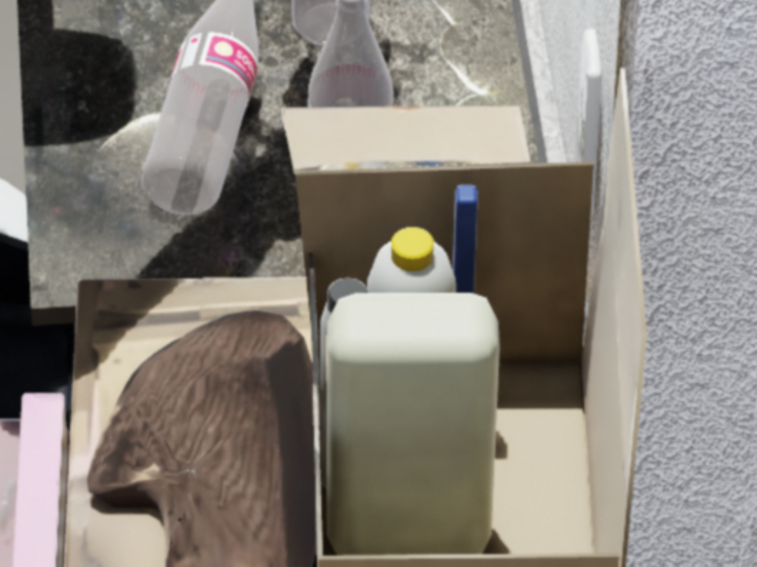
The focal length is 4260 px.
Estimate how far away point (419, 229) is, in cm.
380.6
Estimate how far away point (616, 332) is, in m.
3.786
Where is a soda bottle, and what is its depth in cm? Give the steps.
Position in the image: (232, 43)
Opposite edges: (171, 76), (249, 99)
Span in pixels = √((249 − 171)² + (99 − 76)²) = 81 px
Actual span ≈ 8.4 cm
Depth = focal length × actual span / span in pixels = 4260 × 8.4 / 81 = 441.8 cm
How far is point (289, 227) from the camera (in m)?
4.278
